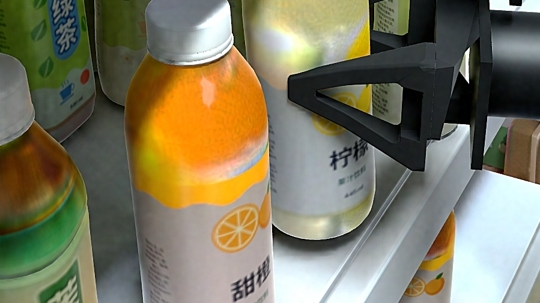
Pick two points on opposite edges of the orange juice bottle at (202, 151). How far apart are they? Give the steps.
Actual size ≈ 6.5 cm
Opposite edges: (127, 155), (268, 148)
Apparent size = √((268 − 127)² + (155 − 148)²) = 141 px
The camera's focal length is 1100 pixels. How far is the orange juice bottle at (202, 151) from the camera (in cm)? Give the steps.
Depth = focal length × actual size / apparent size = 1100 × 6.5 / 141 = 50.7 cm
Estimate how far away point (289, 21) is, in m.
0.550
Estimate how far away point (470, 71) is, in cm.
62.3
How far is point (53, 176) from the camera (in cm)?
41.5
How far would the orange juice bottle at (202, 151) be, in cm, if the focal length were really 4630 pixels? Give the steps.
Depth = focal length × actual size / apparent size = 4630 × 6.5 / 141 = 213.4 cm
